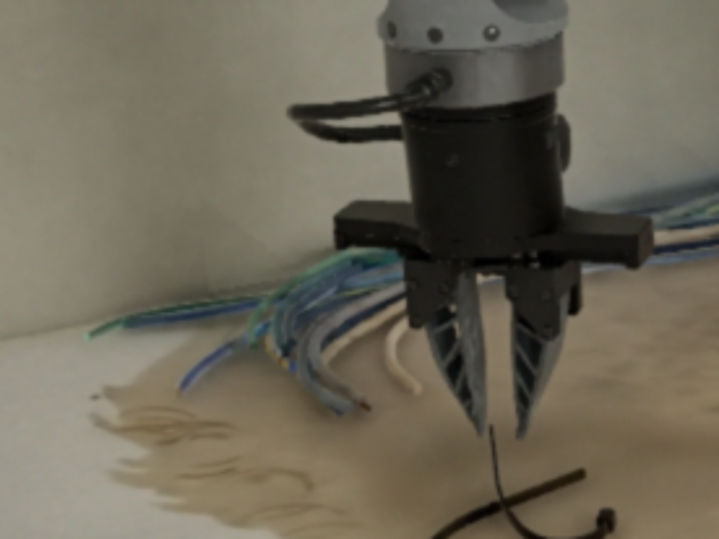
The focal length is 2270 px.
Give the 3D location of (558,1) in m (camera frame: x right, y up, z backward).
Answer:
(0.084, 0.113, -0.963)

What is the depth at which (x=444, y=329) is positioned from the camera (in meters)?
1.03

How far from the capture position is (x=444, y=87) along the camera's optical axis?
0.93m

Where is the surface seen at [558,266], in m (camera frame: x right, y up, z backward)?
(0.086, 0.001, -0.983)

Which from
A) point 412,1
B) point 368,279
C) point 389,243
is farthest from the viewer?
point 368,279

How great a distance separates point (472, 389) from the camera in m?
1.02

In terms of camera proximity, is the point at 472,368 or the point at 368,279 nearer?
the point at 472,368

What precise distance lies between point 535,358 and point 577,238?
0.07 meters

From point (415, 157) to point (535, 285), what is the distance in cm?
7.6

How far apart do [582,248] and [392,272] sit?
36.2cm

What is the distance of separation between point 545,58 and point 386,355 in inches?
12.16

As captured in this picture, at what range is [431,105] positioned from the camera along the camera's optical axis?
3.105ft

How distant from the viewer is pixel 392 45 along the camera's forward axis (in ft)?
3.14

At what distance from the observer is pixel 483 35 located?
3.045 feet

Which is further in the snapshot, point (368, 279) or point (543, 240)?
point (368, 279)

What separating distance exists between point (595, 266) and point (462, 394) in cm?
33.0

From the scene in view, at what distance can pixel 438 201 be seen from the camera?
38.10 inches

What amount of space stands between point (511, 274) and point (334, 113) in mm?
127

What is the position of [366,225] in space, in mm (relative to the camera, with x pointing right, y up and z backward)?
(3, 20, -1008)

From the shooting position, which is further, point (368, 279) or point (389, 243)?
point (368, 279)

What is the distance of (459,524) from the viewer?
3.340 ft

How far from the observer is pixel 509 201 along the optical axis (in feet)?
3.15

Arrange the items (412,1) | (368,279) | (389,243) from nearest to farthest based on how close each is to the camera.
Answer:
(412,1), (389,243), (368,279)
